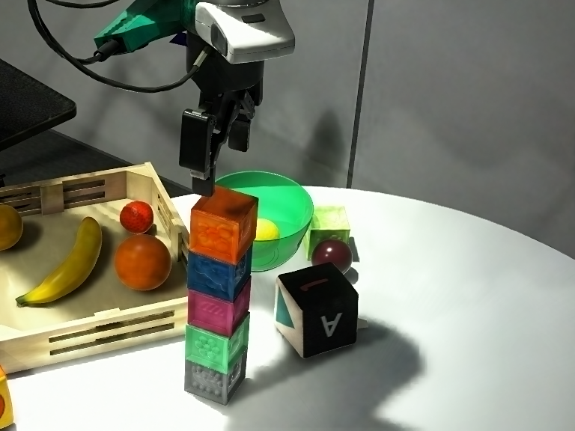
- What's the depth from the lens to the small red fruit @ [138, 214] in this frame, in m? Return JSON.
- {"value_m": 1.55}
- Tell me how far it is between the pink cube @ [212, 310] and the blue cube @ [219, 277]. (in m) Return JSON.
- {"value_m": 0.05}
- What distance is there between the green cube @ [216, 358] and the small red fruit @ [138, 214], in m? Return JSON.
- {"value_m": 0.32}
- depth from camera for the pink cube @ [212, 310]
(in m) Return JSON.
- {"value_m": 1.26}
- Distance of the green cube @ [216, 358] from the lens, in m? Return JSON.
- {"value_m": 1.30}
